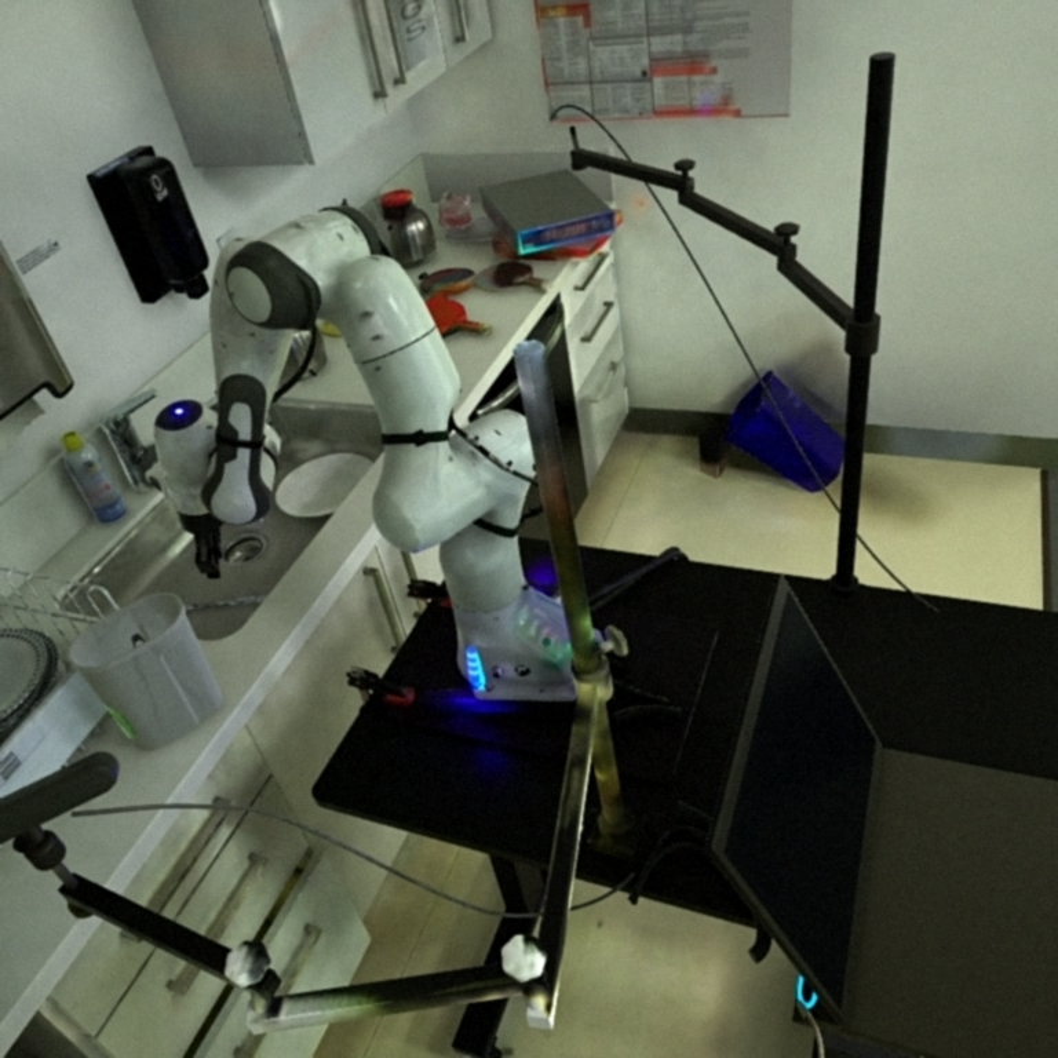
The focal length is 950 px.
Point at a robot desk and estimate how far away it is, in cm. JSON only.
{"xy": [597, 802], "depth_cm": 127.4}
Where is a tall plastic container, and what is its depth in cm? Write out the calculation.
Location: (175, 690)
Edge pixels: (114, 611), (184, 734)
Span in the image = √((184 − 114)² + (734 − 611)²) = 142 px
Actual span ≈ 21.6 cm
Depth = focal length × actual span ÷ span in the image = 950 × 21.6 ÷ 142 = 144.5 cm
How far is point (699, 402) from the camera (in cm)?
321.7
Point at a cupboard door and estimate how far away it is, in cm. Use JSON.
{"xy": [338, 83], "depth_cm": 203.9}
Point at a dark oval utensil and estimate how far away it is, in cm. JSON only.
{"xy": [524, 274], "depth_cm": 251.3}
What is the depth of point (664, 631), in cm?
148.1
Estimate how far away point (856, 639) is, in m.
1.42
